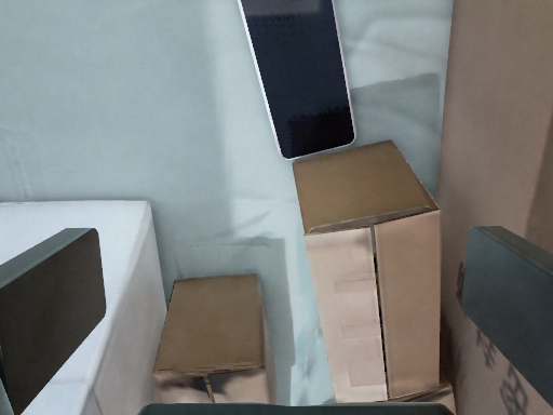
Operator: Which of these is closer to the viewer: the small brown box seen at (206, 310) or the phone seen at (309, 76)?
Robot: Going with the phone.
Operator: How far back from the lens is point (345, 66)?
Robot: The camera is 15.5in from point (345, 66).
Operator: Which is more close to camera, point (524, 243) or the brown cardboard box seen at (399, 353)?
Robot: Point (524, 243) is nearer.
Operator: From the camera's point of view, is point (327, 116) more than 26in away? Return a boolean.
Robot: false
